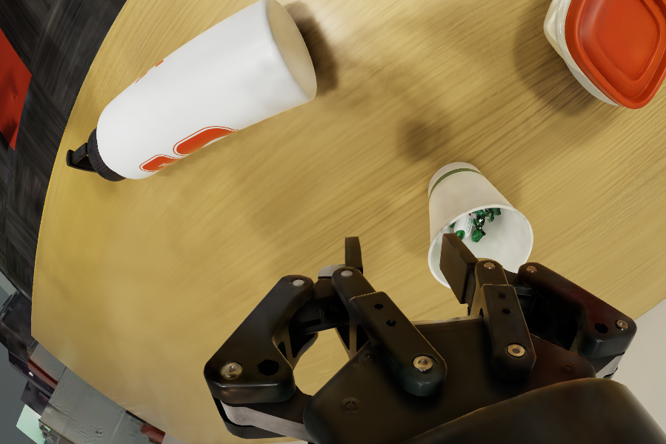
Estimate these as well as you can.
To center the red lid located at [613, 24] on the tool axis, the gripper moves 17 cm right and 16 cm up.
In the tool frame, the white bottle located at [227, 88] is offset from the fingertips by 11 cm left, 9 cm up and 6 cm forward.
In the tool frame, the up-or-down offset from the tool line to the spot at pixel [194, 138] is 5 cm up.
